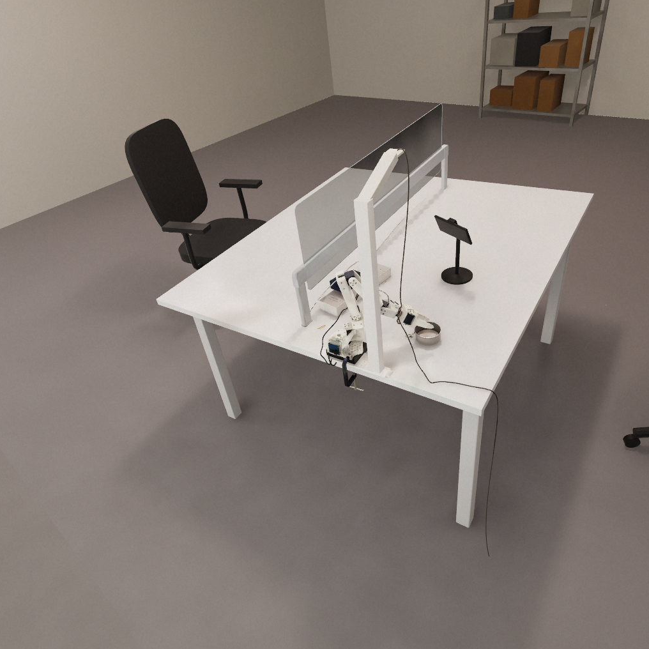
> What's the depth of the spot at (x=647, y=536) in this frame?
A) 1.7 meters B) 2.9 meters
A
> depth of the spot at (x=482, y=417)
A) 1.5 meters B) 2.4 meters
A
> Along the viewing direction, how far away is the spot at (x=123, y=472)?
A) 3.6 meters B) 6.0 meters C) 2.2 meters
C
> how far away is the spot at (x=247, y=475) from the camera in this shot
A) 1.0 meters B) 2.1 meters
B
